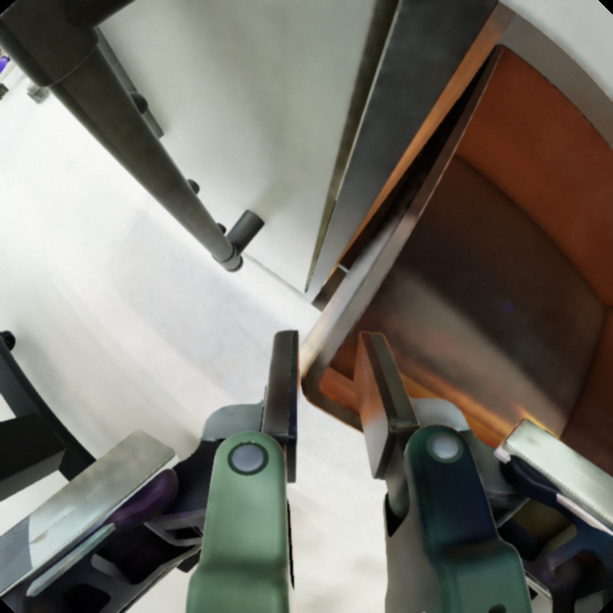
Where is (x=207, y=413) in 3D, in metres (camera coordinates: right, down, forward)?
(-0.149, 0.161, 0.402)

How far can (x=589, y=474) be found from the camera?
2.8cm

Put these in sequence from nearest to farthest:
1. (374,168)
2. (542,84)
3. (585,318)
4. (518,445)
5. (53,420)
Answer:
1. (518,445)
2. (374,168)
3. (542,84)
4. (585,318)
5. (53,420)

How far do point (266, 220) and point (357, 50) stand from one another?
0.141 m

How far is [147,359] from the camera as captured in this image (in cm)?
40.5

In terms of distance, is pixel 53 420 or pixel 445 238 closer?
pixel 445 238

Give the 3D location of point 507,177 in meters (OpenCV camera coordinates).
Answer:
(0.184, -0.118, 0.205)

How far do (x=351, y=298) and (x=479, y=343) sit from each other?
18.3 centimetres

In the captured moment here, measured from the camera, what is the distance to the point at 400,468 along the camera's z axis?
0.156 ft

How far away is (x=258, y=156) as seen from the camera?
0.320 ft

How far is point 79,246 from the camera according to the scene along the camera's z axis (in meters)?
0.414

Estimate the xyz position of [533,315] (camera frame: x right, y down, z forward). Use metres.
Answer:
(0.213, 0.009, 0.216)

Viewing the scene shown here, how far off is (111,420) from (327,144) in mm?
523

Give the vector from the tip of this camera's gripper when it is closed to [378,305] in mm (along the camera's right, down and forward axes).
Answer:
(47, -18, 122)

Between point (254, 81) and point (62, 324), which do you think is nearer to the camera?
point (254, 81)

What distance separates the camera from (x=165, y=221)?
423 millimetres

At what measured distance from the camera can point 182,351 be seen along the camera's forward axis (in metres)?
0.408

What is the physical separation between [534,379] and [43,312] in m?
0.748

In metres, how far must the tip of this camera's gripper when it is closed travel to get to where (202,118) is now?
0.101

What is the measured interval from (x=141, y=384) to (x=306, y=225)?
1.332 feet

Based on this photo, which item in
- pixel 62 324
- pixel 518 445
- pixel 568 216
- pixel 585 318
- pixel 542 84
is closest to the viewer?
pixel 518 445

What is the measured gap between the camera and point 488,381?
209mm

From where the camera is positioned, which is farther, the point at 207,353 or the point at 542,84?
the point at 207,353

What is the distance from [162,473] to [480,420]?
25.2 cm

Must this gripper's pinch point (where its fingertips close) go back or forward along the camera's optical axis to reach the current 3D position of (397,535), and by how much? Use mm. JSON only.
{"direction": "back", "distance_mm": 49}

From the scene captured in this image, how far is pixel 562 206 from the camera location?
180 millimetres

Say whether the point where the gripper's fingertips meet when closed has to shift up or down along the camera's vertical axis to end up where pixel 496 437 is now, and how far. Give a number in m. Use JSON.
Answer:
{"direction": "down", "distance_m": 0.101}
